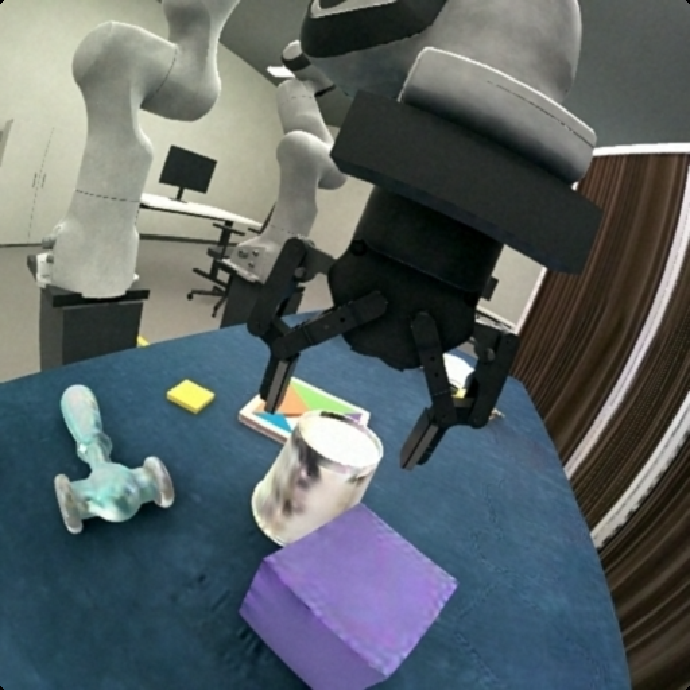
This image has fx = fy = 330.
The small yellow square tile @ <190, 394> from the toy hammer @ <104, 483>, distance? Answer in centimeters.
16.2
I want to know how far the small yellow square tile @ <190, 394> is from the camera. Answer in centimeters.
30.1
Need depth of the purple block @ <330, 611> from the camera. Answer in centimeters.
10.4
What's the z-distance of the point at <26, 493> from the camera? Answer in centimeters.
12.7
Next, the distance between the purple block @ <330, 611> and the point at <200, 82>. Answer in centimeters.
58.0
